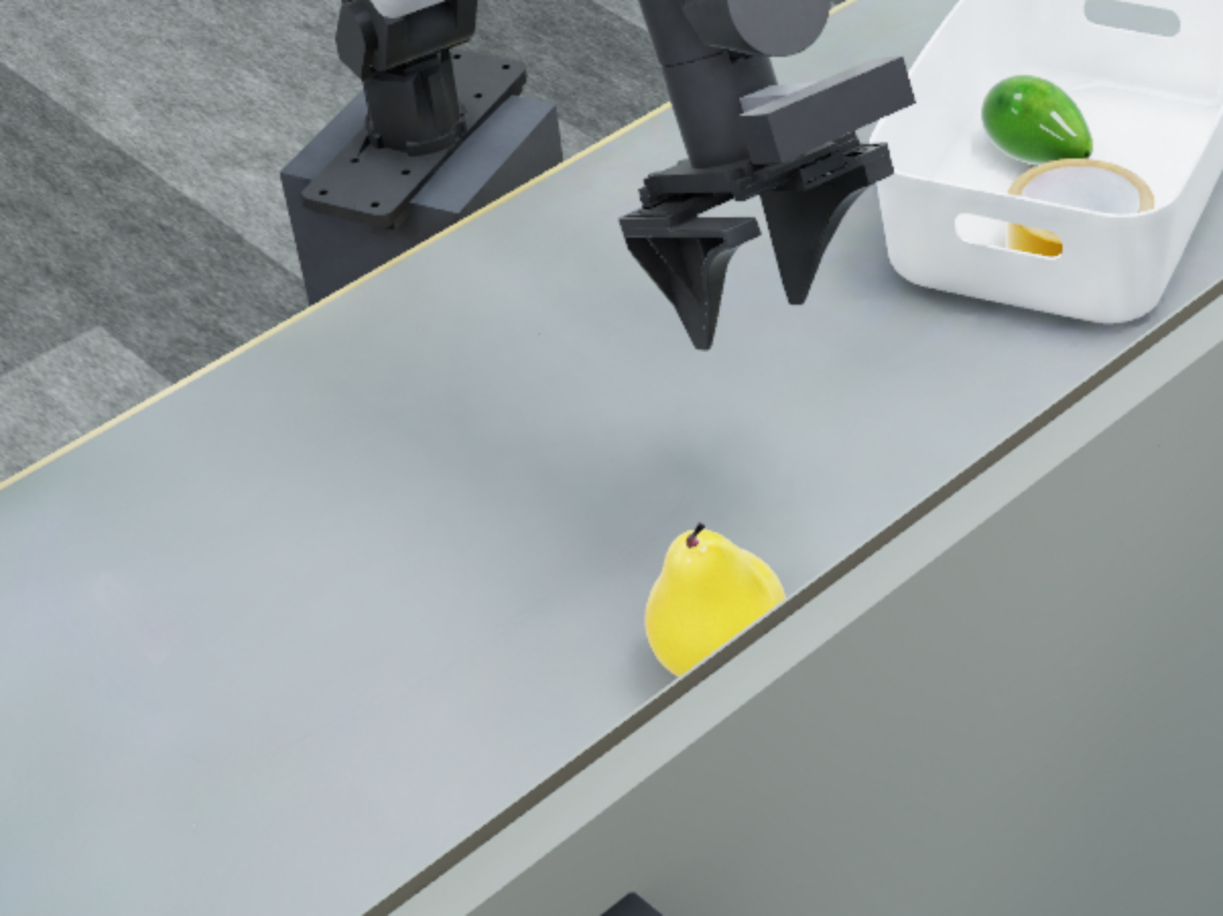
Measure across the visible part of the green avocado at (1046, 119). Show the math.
True size ≈ 7.3 cm
Edges: (981, 119), (1086, 119)
Apparent size = 1086 - 981 = 105 px
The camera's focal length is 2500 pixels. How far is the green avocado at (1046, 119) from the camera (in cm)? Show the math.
Distance from the camera = focal length * true size / apparent size = 2500 * 7.3 / 105 = 173.8 cm
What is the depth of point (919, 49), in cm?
181.4
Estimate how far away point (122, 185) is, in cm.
306.5
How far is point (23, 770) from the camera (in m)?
1.305
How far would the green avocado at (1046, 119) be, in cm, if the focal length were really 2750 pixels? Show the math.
Distance from the camera = focal length * true size / apparent size = 2750 * 7.3 / 105 = 191.2 cm
